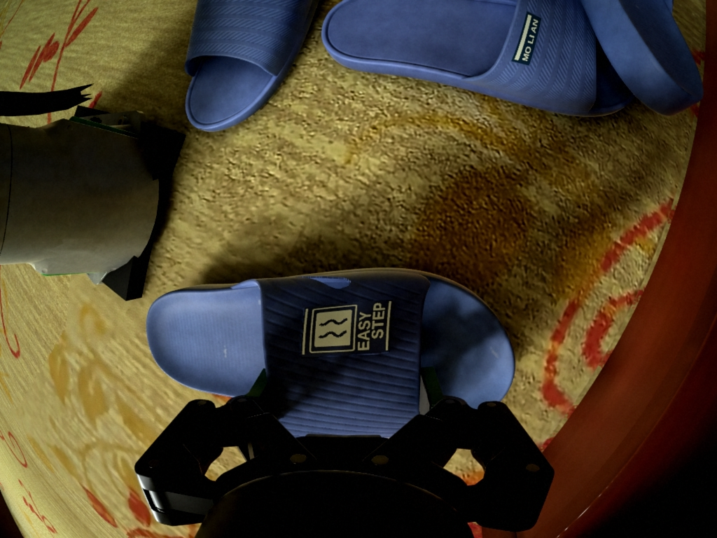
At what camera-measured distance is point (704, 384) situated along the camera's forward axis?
0.385 feet

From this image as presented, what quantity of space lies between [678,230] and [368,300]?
0.245 meters

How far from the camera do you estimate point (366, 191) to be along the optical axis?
0.793ft

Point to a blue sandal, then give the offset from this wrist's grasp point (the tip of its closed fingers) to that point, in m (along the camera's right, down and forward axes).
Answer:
(646, 50), offset (0.171, -0.194, -0.083)

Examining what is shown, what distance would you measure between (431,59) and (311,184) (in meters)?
0.130

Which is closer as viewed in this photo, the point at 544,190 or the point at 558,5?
the point at 558,5

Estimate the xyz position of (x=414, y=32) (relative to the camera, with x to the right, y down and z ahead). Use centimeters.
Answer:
(4.2, -17.6, 20.7)

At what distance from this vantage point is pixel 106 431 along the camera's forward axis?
35.0cm

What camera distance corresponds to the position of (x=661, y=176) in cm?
18.7

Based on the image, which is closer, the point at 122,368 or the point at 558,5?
the point at 558,5

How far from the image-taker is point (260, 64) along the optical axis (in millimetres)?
220

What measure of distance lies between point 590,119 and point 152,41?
0.447 meters

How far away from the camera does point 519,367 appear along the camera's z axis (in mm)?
228

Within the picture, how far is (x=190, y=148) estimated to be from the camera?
272mm

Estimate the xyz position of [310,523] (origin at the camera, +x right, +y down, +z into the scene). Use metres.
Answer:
(-0.008, 0.045, 0.047)

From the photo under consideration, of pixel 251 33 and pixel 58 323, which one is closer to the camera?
pixel 251 33

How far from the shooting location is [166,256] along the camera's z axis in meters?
0.288

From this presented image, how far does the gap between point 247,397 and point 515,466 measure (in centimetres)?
11.7
